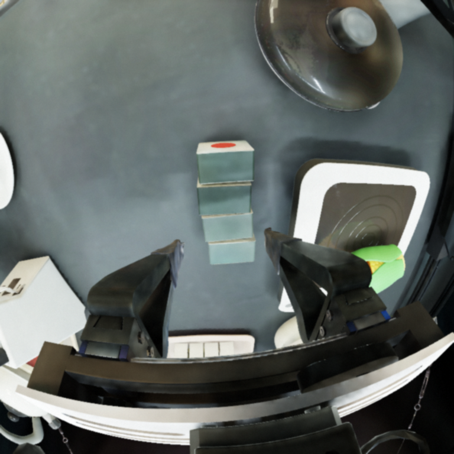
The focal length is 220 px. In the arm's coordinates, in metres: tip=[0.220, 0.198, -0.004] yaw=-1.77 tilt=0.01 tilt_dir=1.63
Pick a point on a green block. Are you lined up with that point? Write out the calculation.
Green block: at (229, 226)
Spot straight below the gripper: (222, 231)
Offset right in the image ≈ 0.005 m
Offset up in the image ≈ 0.004 m
Image right, in the arm's axes = (cos(yaw), sin(yaw)) = (cos(-1.77), sin(-1.77)) = (-0.198, -0.980)
Image up, in the arm's axes = (-sin(yaw), cos(yaw)) = (0.980, -0.198)
Move = offset right × image right + offset up × image up = 0.005 × (-0.198, -0.980) + 0.004 × (0.980, -0.198) = (0.003, -0.006) m
New position = tip + move = (0.220, 0.198) + (0.003, -0.006) = (0.223, 0.192) m
Distance to move = √(0.003² + (-0.006)²) = 0.007 m
Lined up (within 0.02 m)? 0.007 < 0.02, so yes
